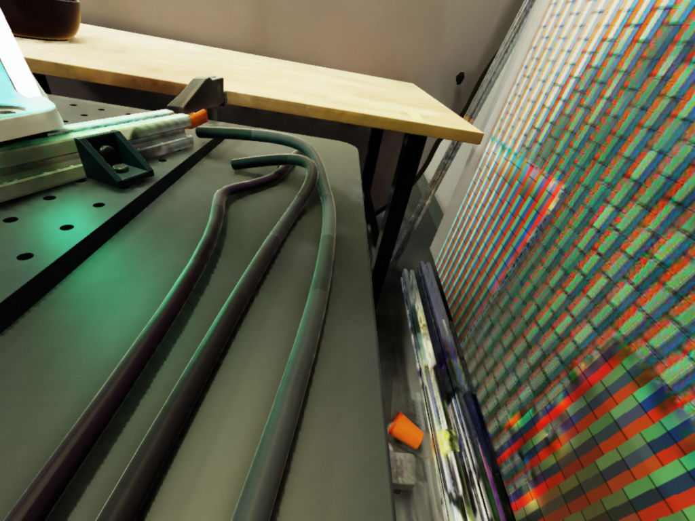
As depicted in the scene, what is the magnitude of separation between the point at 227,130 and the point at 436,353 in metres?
0.963

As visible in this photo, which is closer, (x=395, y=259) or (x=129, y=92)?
(x=129, y=92)

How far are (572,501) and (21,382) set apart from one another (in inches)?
26.85

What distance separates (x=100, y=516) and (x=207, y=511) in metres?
0.024

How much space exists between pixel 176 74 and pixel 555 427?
0.885 m

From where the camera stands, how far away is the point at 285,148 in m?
0.329

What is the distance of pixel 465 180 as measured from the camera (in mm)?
1116

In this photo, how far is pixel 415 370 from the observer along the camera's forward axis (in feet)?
3.398

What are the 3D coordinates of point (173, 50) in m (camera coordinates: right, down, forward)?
(-0.419, -0.506, 0.777)

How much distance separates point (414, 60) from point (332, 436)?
116.5 cm

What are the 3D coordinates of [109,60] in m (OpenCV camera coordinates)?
(-0.410, -0.346, 0.557)

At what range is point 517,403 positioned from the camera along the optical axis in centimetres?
65.3

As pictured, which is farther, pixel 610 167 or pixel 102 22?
pixel 102 22

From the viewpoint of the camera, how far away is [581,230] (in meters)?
0.578

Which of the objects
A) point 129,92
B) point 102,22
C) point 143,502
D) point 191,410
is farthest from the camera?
point 129,92

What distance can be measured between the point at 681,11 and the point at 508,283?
0.521 m

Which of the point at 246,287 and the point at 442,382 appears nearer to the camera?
the point at 246,287

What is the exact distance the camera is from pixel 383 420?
113 millimetres

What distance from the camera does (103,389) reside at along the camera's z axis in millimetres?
96

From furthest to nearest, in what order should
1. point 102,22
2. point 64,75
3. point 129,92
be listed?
point 129,92 > point 102,22 > point 64,75

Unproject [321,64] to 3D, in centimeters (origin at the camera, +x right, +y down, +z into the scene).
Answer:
(-8.3, -62.5, 103.0)

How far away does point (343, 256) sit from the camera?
0.191 metres

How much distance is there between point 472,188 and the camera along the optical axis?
1043 millimetres
